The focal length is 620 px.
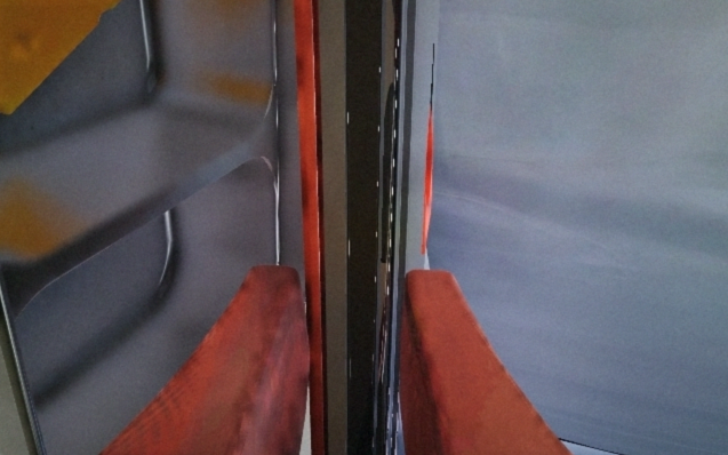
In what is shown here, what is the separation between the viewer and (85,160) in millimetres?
183

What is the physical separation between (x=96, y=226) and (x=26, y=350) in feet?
0.254

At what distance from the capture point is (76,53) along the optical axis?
20.0 centimetres

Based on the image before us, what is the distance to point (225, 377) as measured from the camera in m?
0.064

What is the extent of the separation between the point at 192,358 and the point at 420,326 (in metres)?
0.026

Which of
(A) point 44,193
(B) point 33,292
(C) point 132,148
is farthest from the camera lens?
(C) point 132,148

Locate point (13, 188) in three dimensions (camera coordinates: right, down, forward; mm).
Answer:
(-92, -10, 161)

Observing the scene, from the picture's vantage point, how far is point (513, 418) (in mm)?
58

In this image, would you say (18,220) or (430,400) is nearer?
(430,400)

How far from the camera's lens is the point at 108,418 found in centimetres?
20.7

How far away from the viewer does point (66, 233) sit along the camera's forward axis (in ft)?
0.477

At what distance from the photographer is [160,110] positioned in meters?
0.231

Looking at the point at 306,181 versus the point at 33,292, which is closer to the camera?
the point at 306,181

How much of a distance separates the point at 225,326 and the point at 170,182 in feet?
0.382

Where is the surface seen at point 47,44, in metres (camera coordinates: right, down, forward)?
(-0.085, -0.049, 0.165)

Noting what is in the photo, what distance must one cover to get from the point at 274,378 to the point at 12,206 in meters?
0.115

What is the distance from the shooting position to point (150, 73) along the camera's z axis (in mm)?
236

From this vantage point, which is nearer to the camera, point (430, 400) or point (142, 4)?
point (430, 400)

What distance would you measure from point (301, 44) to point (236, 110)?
0.168 m

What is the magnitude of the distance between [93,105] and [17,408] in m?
0.122

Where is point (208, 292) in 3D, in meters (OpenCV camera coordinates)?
(-0.067, 0.028, 0.267)

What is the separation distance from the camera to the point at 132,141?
201 mm

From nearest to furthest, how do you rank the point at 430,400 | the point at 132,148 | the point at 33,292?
1. the point at 430,400
2. the point at 33,292
3. the point at 132,148
